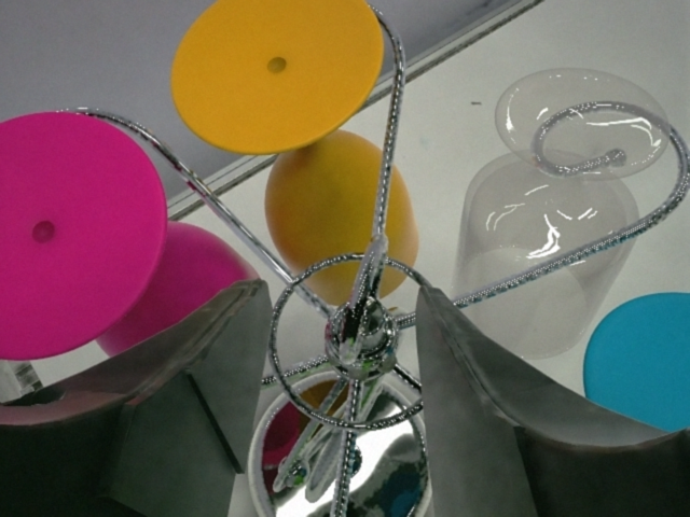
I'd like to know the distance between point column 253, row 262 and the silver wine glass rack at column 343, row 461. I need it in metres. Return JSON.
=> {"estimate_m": 0.399}
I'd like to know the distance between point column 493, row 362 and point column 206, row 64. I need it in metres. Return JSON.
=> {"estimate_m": 0.153}
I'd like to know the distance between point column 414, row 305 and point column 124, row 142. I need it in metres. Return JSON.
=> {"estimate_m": 0.390}
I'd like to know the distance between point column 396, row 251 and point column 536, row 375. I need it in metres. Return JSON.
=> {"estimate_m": 0.203}
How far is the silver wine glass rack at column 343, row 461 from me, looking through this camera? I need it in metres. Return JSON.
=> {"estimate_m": 0.155}
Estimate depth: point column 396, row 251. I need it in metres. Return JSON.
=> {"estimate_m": 0.290}
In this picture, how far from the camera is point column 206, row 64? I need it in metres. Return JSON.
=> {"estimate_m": 0.196}
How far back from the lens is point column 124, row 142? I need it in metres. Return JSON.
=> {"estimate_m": 0.167}
